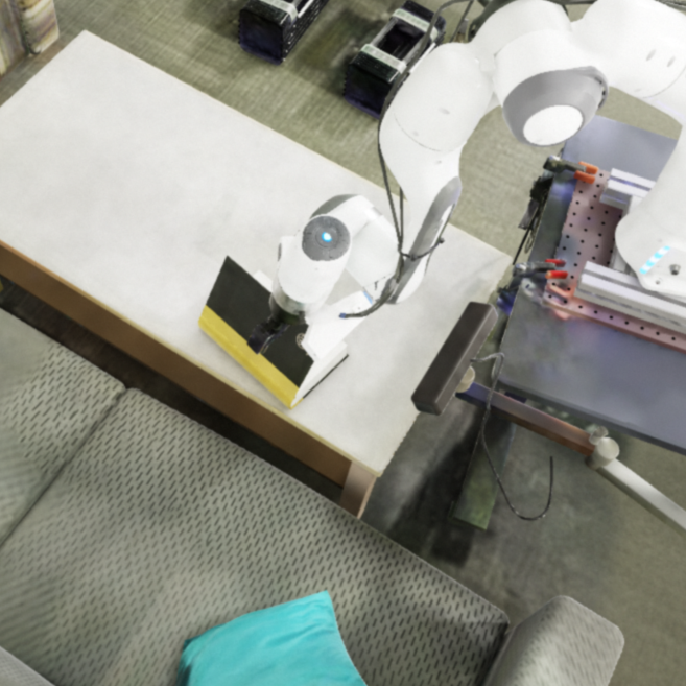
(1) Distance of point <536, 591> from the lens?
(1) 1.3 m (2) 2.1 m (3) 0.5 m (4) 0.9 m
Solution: 2
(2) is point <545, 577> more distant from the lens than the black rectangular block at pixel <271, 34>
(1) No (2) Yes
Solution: 1
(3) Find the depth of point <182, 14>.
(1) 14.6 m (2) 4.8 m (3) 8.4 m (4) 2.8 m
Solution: 4
